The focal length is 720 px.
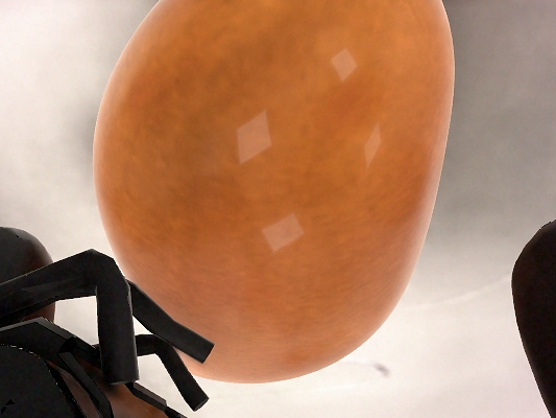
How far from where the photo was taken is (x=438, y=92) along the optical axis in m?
0.110

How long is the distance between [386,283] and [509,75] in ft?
0.199

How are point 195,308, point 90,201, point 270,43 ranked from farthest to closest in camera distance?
point 90,201
point 195,308
point 270,43

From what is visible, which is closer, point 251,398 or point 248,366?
point 248,366

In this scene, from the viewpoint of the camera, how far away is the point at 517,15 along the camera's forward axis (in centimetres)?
15.1

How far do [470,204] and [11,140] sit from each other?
0.116 meters

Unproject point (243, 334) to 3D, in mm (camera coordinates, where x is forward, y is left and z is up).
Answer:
(135, 6, -24)

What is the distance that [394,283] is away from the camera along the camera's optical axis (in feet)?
0.447

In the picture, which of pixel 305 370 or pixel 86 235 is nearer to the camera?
pixel 305 370

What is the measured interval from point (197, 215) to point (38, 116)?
74 mm

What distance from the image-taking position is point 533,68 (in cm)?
16.1

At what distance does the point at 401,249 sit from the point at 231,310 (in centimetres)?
3.2

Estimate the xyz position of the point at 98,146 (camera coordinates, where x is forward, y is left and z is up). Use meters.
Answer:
(0.123, 0.031, 0.011)

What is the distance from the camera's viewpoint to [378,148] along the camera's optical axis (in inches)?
4.15

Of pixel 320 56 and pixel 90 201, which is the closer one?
pixel 320 56

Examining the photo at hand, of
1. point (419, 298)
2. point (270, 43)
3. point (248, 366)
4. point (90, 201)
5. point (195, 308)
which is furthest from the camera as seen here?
point (419, 298)

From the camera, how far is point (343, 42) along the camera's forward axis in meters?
0.098

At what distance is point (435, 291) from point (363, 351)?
37mm

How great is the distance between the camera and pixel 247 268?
116 millimetres

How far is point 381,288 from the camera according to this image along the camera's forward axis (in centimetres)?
13.3

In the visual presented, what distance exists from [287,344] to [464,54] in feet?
0.239

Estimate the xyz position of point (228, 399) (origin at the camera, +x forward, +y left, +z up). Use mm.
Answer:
(258, 18, -68)

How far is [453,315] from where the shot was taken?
0.739ft
